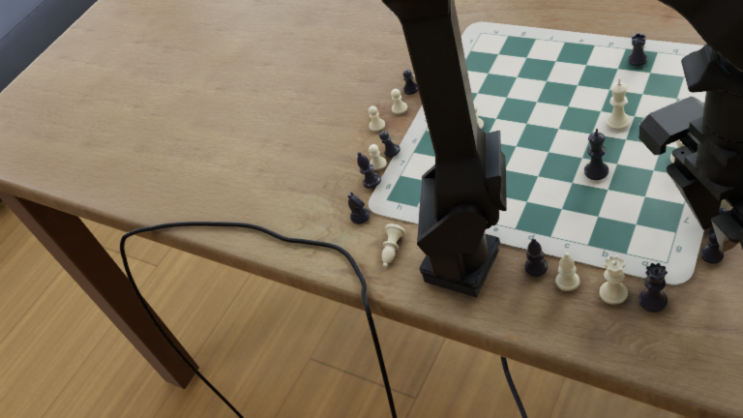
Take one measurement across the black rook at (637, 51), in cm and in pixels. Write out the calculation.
Physical span ≈ 3.9 cm
Endpoints: (637, 32), (637, 65)
Span in the image = 65 - 32 = 33 px
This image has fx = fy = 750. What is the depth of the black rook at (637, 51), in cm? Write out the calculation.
Depth = focal length × physical span / span in the image = 750 × 3.9 / 33 = 88.6 cm
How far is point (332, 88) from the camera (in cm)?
102.0
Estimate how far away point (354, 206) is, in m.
0.837
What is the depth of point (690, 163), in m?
0.638
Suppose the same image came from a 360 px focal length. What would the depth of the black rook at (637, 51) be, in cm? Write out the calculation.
Depth = focal length × physical span / span in the image = 360 × 3.9 / 33 = 42.5 cm
